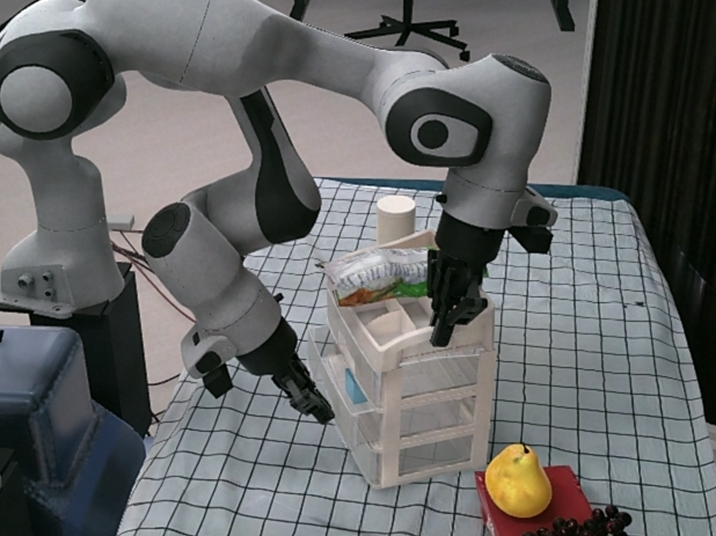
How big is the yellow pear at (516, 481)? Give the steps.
Physical size: about 8.1 cm
Edge pixels: (502, 451), (532, 516)
Size in the image = sqrt((532 - 502)^2 + (516 - 451)^2) = 72 px
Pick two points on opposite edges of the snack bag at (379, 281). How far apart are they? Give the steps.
Physical size: about 6.5 cm
Edge pixels: (375, 249), (382, 300)
Size in the image = sqrt((382 - 375)^2 + (300 - 249)^2) = 51 px
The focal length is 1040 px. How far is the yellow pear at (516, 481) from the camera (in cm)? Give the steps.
Distance = focal length * physical size / size in the image = 1040 * 8.1 / 72 = 117.0 cm
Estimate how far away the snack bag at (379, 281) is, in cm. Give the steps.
Distance = focal length * physical size / size in the image = 1040 * 6.5 / 51 = 132.5 cm
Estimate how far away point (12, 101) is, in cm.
97.6
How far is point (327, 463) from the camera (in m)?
1.374
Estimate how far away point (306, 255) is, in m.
1.851
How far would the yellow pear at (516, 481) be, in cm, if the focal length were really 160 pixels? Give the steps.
Distance = focal length * physical size / size in the image = 160 * 8.1 / 72 = 18.0 cm
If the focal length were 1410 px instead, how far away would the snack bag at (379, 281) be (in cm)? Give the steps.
Distance = focal length * physical size / size in the image = 1410 * 6.5 / 51 = 179.7 cm
